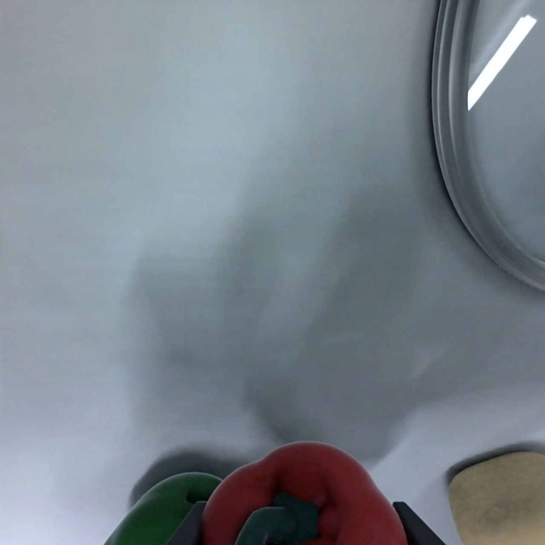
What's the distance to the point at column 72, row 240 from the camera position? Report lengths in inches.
about 4.5in

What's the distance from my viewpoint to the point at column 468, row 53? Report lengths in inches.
about 3.1in

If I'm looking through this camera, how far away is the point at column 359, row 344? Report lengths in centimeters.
about 13.3cm

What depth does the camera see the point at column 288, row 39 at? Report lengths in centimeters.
about 8.6cm

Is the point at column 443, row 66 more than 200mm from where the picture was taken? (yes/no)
no

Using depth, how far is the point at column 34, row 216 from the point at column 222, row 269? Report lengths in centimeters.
about 6.6cm

